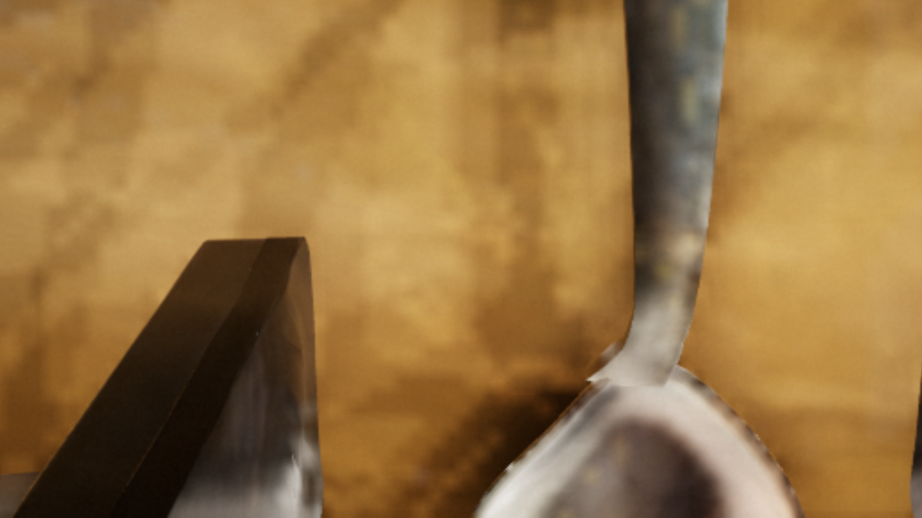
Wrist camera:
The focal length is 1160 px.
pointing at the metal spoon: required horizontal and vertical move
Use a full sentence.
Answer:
The alignment correction needed for the metal spoon in the gripper's frame is 7 millimeters to the right and 25 millimeters down.
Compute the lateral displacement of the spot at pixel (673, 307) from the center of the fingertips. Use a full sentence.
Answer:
To be in line with the spot at pixel (673, 307), the fingertips should slide 7 millimeters to the right.
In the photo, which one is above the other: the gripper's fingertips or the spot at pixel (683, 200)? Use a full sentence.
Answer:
In the photo, the spot at pixel (683, 200) is above the gripper's fingertips.
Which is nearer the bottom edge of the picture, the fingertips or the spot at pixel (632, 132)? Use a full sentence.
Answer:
The fingertips are nearer the bottom of the picture than the spot at pixel (632, 132).
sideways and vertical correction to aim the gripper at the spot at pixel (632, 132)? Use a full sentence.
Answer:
You point straight at the spot at pixel (632, 132) after moving 2 millimeters to the right and 14 millimeters up.
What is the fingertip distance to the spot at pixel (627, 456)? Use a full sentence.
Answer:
The spot at pixel (627, 456) lies roughly 46 millimeters from the fingertips.
